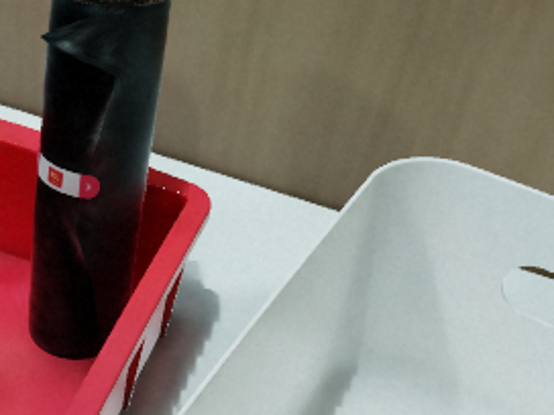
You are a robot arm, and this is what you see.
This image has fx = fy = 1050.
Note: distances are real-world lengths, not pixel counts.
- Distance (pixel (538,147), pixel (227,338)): 174mm.
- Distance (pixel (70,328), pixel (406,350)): 147mm.
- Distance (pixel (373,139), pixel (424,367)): 133mm.
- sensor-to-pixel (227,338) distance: 491mm.
